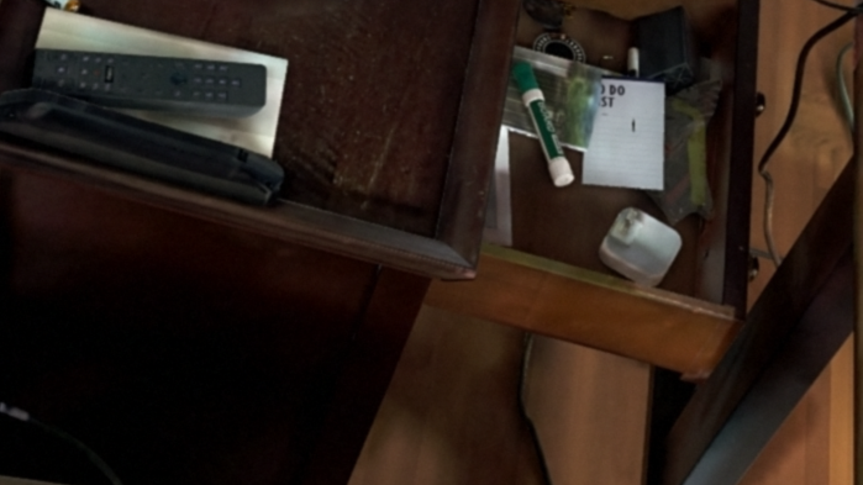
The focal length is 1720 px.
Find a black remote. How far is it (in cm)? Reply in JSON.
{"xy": [220, 89], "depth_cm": 128.3}
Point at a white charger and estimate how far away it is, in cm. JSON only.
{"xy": [652, 251], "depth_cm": 143.9}
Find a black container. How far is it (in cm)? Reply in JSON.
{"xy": [661, 58], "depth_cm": 156.8}
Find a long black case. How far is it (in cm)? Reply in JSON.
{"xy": [35, 112], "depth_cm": 121.6}
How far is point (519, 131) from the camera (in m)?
1.50
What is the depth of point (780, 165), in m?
2.32
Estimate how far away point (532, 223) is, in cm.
145.0
